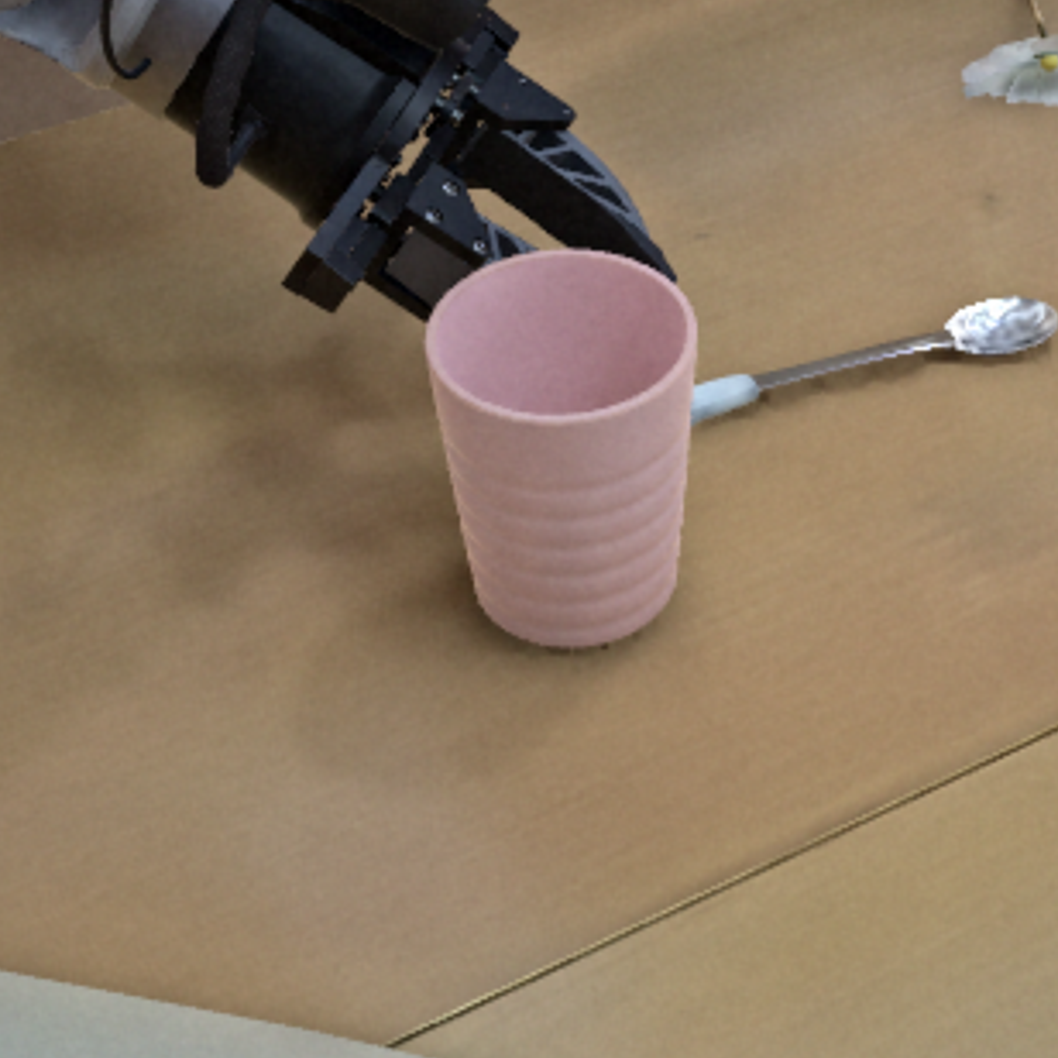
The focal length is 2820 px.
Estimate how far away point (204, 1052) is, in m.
0.75
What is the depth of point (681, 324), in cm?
84.8
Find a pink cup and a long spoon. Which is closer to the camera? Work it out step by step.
Pink cup: pixel (547, 465), depth ≈ 81.6 cm
Long spoon: pixel (980, 331), depth ≈ 100.2 cm
Compare the depths: 81.6 < 100.2
Closer: pink cup
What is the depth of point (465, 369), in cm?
86.2
